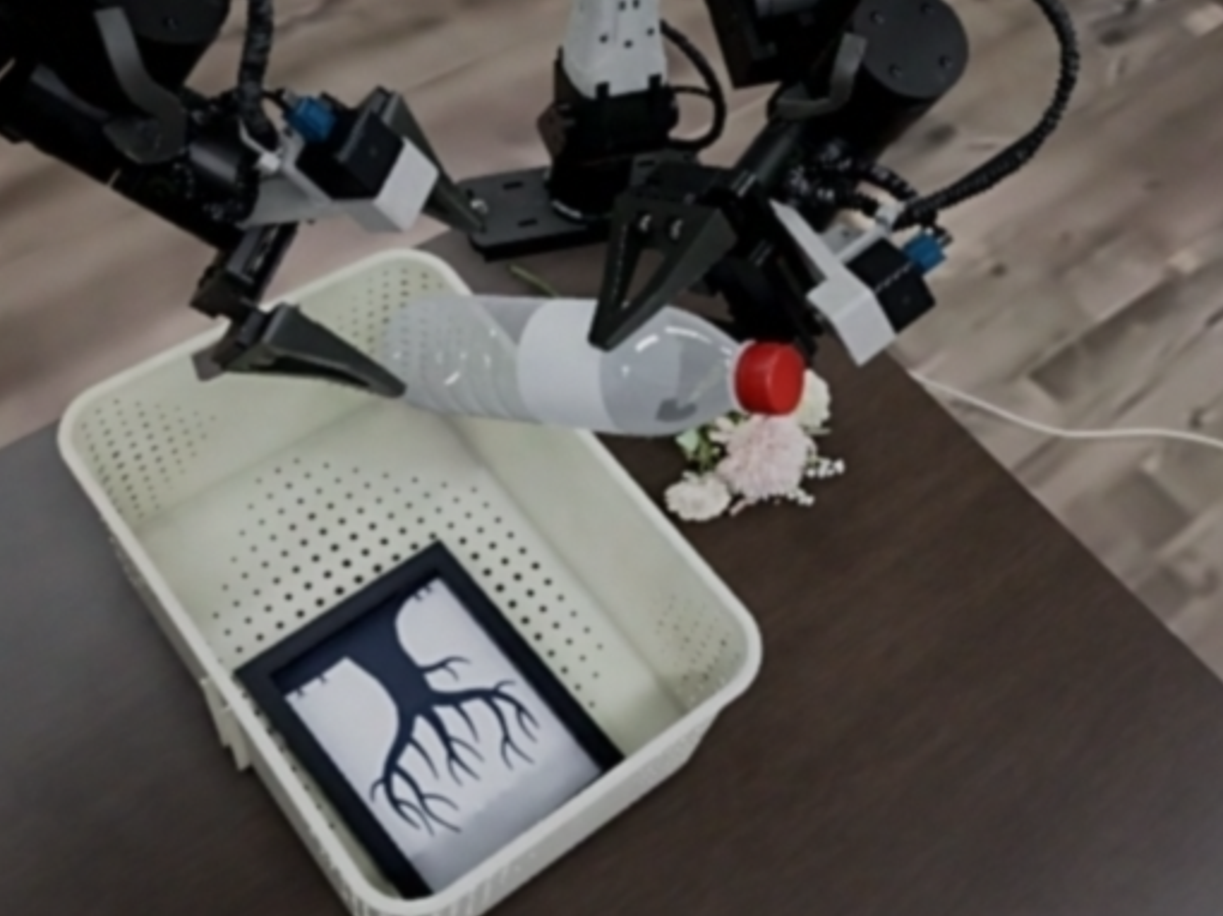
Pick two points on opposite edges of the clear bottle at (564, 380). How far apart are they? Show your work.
Real span ≈ 6.0 cm
Edge pixels: (560, 426), (572, 299)
Span in the image = √((572 - 560)² + (426 - 299)²) = 128 px
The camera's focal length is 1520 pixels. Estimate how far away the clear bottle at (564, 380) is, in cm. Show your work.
Distance = focal length · real span / span in the image = 1520 · 6.0 / 128 = 71.2 cm
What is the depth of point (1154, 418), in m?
2.15
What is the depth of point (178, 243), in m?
2.07
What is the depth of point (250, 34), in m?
0.56
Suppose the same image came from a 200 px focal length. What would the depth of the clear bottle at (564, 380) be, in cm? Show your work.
Distance = focal length · real span / span in the image = 200 · 6.0 / 128 = 9.4 cm
